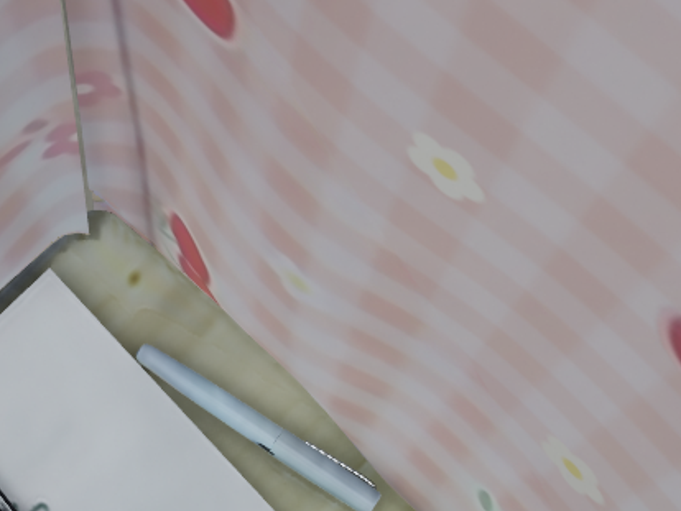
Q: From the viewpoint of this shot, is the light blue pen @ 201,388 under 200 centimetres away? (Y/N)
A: Y.
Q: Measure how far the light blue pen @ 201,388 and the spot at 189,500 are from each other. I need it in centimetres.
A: 5.6 centimetres.
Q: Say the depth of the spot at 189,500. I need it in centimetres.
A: 74.5 centimetres.
